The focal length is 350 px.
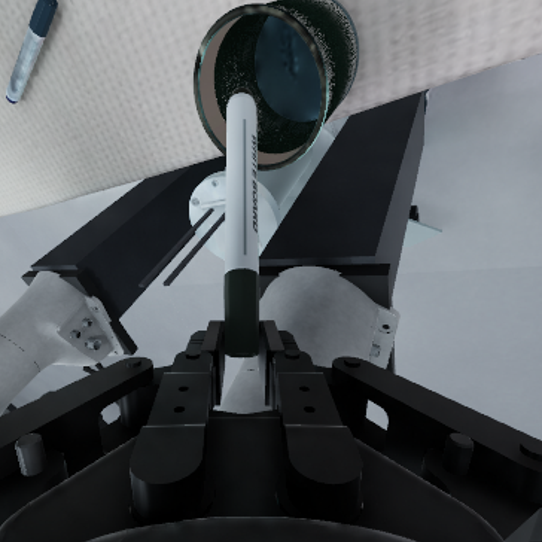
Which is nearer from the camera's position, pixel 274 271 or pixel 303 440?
pixel 303 440

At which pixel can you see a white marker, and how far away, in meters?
(237, 131), 0.184 meters

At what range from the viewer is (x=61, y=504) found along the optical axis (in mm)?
51

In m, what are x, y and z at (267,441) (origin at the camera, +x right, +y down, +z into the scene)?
(-0.001, 0.037, 0.071)

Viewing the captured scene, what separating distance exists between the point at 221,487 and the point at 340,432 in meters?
0.024

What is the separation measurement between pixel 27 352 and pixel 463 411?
63.1 cm

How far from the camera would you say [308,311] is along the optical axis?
1.194 feet

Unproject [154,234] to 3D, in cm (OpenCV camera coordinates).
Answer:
(-26.7, -6.9, 78.3)

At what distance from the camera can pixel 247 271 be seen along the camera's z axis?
0.153m

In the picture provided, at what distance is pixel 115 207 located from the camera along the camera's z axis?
0.815 meters

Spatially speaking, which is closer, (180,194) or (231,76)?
(231,76)

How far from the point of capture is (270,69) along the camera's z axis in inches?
12.48

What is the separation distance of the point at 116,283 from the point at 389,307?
1.709 ft

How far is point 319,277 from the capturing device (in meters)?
0.394

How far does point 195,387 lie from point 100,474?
28mm

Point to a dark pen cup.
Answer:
[307,84]

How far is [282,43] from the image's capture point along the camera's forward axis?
30.5cm

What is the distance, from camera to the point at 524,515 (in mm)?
64

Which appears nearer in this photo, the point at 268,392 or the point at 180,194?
the point at 268,392
